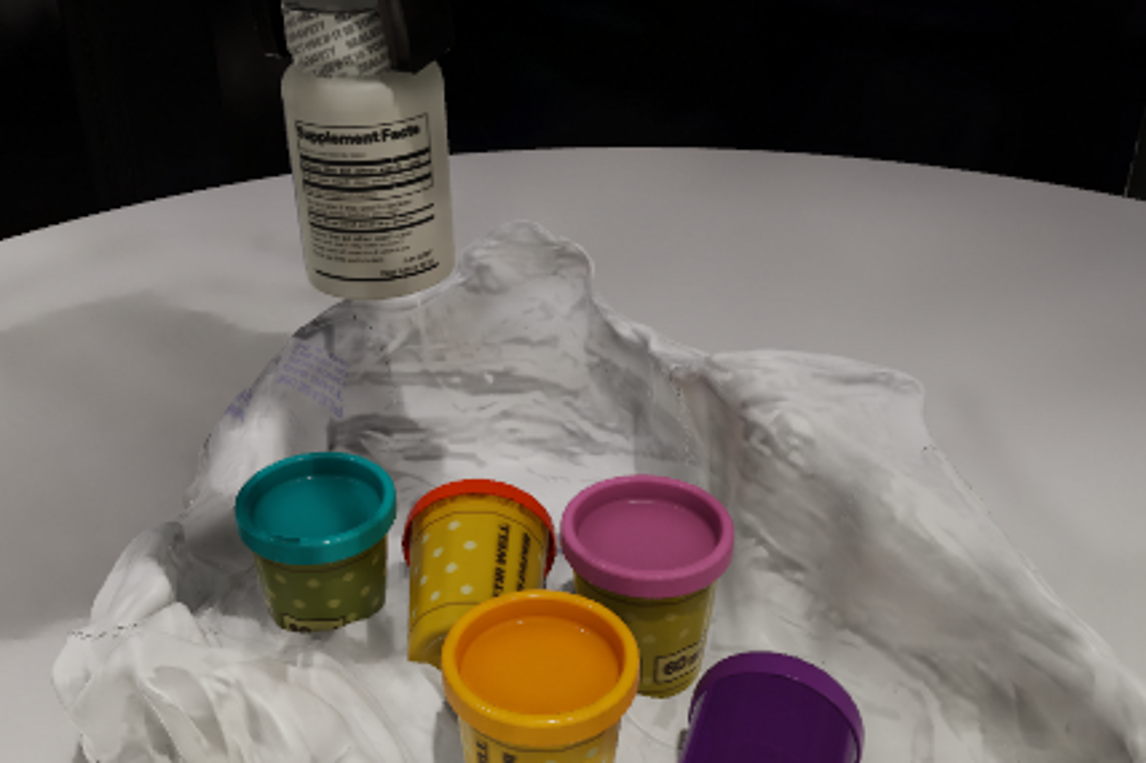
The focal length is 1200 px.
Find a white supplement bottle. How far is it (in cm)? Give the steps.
Position in the image: (370, 172)
Edges: (361, 75), (377, 299)
Apparent size = sqrt((377 - 361)^2 + (299 - 75)^2) = 225 px
Physical size: about 6.5 cm
Depth = focal length * physical size / apparent size = 1200 * 6.5 / 225 = 34.7 cm
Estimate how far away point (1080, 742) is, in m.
0.292
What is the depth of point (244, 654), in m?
0.318
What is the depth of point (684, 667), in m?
0.358
